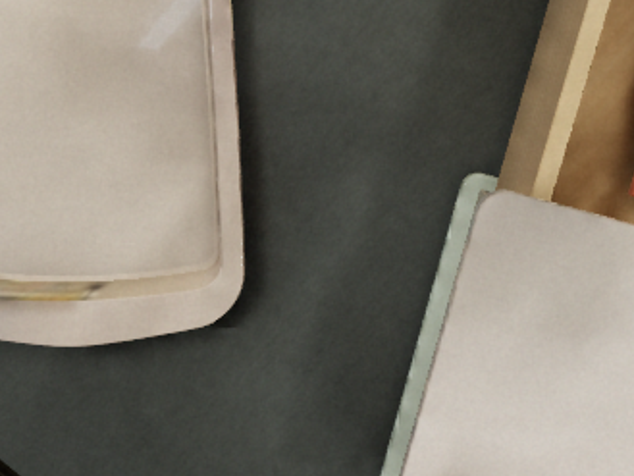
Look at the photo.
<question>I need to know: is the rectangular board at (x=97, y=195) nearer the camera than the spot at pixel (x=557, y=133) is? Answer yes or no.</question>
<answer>No.</answer>
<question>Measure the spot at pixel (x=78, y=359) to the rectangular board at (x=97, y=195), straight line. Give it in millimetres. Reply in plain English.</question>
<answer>Straight line: 74 millimetres.</answer>
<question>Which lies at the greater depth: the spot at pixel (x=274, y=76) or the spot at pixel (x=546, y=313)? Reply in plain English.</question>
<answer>The spot at pixel (x=274, y=76), by depth.</answer>
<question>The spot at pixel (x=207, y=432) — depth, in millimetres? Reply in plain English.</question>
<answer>Depth: 297 millimetres.</answer>
